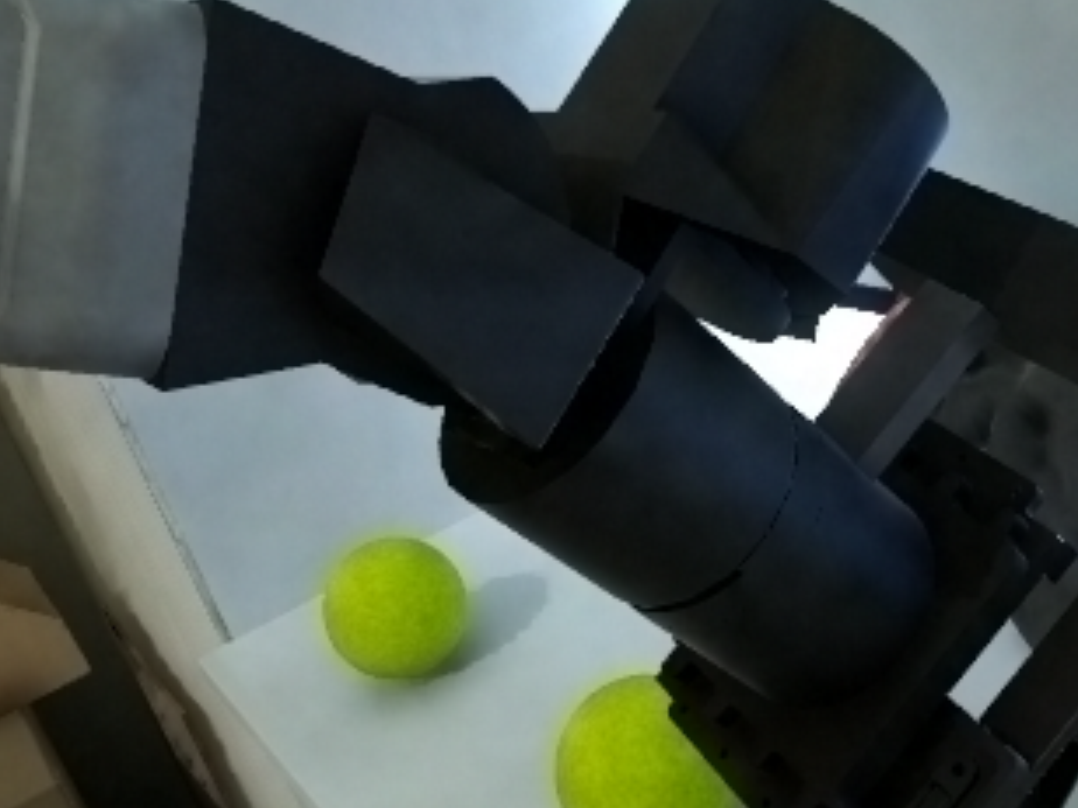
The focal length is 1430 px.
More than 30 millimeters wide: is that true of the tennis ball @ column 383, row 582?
yes
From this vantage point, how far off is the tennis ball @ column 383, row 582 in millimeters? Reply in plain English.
The estimated depth of the tennis ball @ column 383, row 582 from the camera is 634 millimeters.
